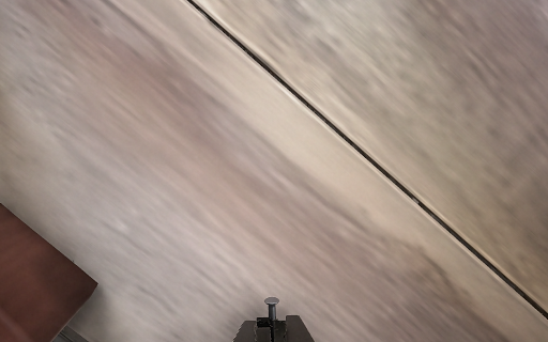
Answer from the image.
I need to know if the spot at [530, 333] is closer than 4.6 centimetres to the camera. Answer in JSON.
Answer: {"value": false}
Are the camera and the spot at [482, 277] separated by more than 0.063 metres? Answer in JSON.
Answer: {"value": true}
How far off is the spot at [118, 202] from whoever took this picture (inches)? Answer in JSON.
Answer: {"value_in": 3.8}
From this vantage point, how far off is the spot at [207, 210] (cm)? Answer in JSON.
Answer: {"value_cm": 9.8}
